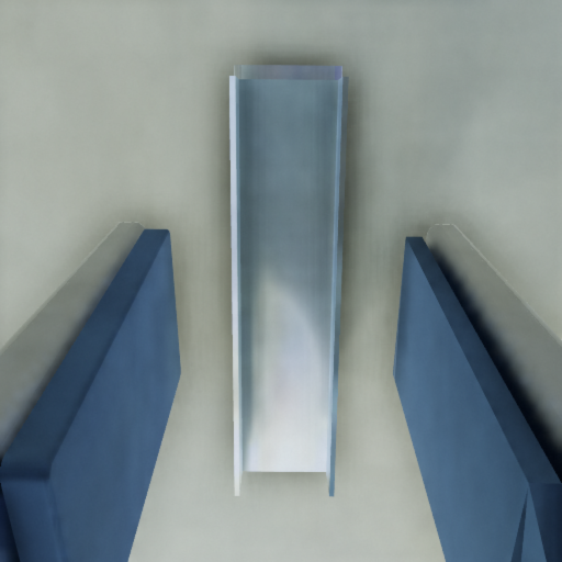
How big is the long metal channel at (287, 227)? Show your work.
Real size ≈ 5.0 cm
Opposite edges: (285, 471), (289, 80)
Size in pixels = √((289 - 285)² + (471 - 80)²) = 391 px
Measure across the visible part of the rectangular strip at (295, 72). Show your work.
Real size ≈ 1.3 cm
Opposite edges: (233, 72), (342, 72)
Size in pixels = 342 - 233 = 109 px
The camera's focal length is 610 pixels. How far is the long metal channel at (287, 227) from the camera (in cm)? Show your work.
Depth = focal length × real size / size in pixels = 610 × 5.0 / 391 = 7.8 cm
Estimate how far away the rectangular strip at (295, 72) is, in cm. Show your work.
Depth = focal length × real size / size in pixels = 610 × 1.3 / 109 = 7.3 cm
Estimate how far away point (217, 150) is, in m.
0.085
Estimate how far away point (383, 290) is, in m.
0.090
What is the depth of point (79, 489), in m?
0.043
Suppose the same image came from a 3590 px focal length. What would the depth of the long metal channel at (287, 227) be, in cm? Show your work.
Depth = focal length × real size / size in pixels = 3590 × 5.0 / 391 = 45.9 cm
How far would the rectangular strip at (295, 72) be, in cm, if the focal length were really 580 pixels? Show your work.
Depth = focal length × real size / size in pixels = 580 × 1.3 / 109 = 6.9 cm
